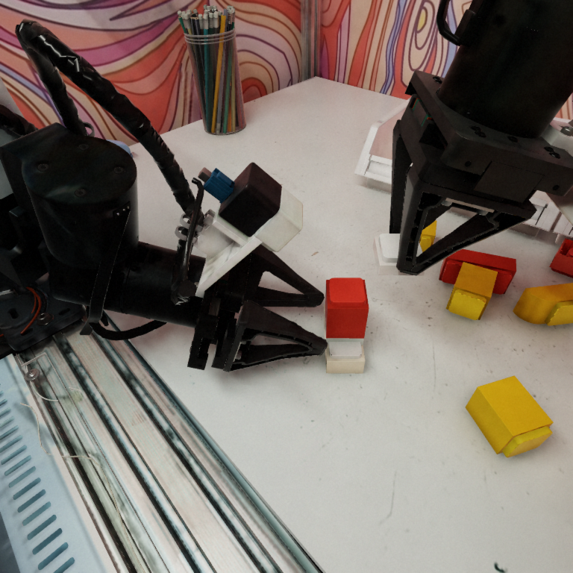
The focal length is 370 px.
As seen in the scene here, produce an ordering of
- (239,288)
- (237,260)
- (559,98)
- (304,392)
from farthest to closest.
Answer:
1. (304,392)
2. (239,288)
3. (237,260)
4. (559,98)

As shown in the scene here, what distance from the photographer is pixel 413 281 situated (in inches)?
15.63

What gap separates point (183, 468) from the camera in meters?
0.277

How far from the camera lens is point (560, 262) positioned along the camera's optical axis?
0.386 metres

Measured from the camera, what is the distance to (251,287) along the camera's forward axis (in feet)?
1.071

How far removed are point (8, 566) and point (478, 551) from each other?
0.978 ft

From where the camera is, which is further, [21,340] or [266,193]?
[21,340]

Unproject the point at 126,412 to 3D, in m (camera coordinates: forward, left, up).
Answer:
(0.312, 0.134, -0.105)

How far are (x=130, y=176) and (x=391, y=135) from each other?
0.430 meters

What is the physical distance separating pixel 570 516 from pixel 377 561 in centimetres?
12.9

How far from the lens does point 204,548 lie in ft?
0.792

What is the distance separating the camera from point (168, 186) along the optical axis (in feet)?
1.851

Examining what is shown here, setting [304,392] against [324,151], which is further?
[324,151]

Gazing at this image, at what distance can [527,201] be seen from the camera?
0.199 meters

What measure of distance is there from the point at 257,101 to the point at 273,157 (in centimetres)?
26.8

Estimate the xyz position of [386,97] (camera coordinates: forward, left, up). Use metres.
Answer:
(0.783, -0.209, 0.396)

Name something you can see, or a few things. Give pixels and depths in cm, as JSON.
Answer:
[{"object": "long white toy brick", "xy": [354, 363], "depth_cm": 31.2}, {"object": "yellow curved toy brick", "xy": [541, 310], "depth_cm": 33.7}]

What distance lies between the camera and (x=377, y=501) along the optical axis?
0.827ft
